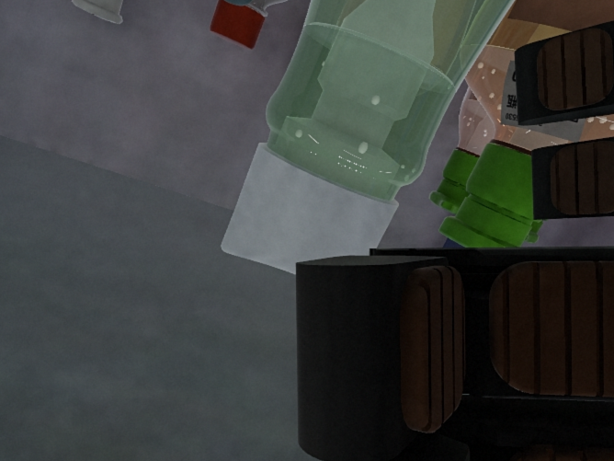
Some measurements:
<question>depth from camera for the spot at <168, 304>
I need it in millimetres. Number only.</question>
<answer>188</answer>
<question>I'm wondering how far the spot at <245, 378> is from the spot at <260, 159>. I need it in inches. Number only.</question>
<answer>3.4</answer>
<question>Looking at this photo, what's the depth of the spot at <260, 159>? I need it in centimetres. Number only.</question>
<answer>11.7</answer>
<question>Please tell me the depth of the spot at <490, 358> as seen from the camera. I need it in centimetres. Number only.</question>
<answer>6.4</answer>
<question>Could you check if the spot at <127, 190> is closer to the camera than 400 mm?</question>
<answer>yes</answer>
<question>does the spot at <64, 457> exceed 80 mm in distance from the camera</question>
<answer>yes</answer>
